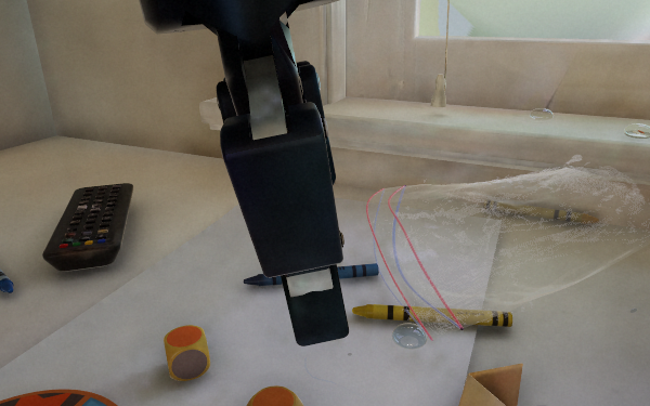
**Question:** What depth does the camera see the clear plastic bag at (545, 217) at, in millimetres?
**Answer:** Measured from the camera, the clear plastic bag at (545, 217) is 271 mm away.

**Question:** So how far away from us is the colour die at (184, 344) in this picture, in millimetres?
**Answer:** The estimated depth of the colour die at (184, 344) from the camera is 241 mm.

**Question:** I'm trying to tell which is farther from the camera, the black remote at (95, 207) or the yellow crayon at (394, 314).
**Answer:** Between the black remote at (95, 207) and the yellow crayon at (394, 314), the greater distance from the camera belongs to the black remote.

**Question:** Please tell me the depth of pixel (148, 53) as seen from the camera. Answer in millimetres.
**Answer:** Pixel (148, 53) appears at a camera distance of 591 mm.

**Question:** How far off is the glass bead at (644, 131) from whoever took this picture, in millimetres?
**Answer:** Seen from the camera, the glass bead at (644, 131) lies at a depth of 355 mm.

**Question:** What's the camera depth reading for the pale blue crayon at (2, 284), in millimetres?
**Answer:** The pale blue crayon at (2, 284) has a depth from the camera of 326 mm.

